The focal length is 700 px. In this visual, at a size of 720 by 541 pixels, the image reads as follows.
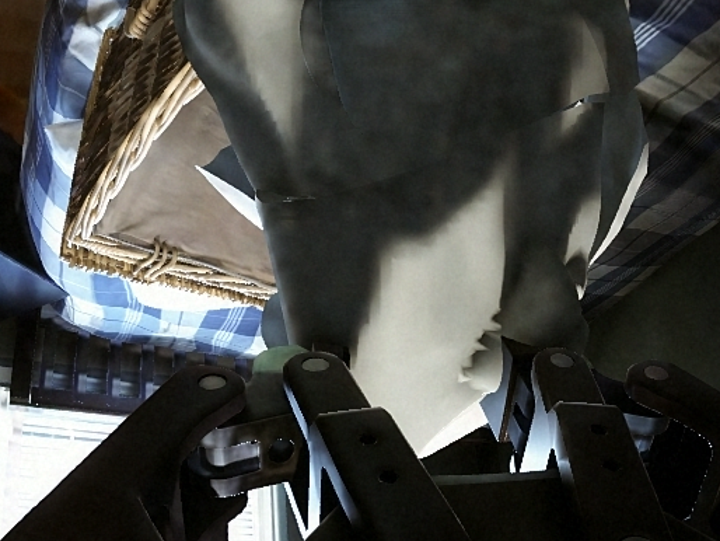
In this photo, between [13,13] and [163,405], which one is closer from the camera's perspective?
[163,405]

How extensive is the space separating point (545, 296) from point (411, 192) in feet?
0.126

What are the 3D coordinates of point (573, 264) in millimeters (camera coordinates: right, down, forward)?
(53, -2, 168)

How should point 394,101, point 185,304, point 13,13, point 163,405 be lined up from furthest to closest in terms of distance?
point 13,13, point 185,304, point 394,101, point 163,405

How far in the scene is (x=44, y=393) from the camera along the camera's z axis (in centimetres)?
183.9

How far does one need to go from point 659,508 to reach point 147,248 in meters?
0.631

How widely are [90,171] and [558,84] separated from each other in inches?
22.28

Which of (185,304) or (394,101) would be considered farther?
(185,304)

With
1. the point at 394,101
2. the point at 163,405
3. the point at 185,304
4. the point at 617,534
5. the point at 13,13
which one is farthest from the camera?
the point at 13,13

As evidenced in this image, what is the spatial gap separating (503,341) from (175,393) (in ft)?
0.227

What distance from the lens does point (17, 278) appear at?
1.640m

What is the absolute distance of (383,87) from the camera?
0.437 feet

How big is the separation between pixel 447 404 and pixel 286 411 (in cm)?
4.4

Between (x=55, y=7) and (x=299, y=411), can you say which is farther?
(x=55, y=7)

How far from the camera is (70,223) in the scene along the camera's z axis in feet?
2.051

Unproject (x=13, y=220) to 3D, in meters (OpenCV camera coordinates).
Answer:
(-0.854, -0.133, 1.594)

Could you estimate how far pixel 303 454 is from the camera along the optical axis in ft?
0.409

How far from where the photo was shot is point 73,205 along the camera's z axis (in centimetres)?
64.1

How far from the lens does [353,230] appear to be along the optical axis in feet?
0.429

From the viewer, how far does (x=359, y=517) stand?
0.083 m

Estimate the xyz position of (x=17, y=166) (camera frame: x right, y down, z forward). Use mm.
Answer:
(-870, -279, 1642)

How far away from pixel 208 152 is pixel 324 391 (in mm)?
653

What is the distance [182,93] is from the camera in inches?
18.79
